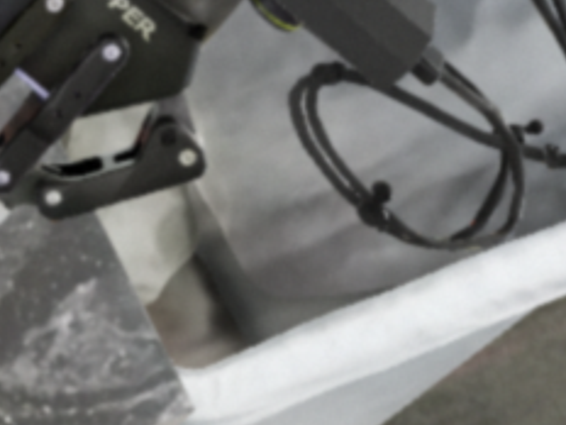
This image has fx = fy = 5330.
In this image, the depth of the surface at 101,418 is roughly 7.0 feet.
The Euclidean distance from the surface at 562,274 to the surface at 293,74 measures 1.0 feet.
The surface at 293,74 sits 8.9 feet from the camera.
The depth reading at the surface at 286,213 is 9.2 feet.
